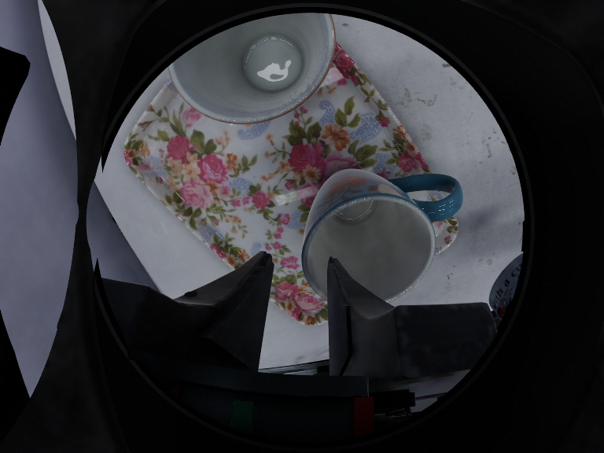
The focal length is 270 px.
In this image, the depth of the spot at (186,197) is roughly 249 mm.
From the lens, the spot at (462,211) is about 250 mm away.
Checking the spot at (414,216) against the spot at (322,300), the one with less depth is the spot at (414,216).
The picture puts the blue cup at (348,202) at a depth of 135 mm.
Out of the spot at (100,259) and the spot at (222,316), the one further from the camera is the spot at (100,259).
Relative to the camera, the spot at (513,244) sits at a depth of 268 mm.
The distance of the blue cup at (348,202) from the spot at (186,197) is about 181 mm.
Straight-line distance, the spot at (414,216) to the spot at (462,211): 129 mm.
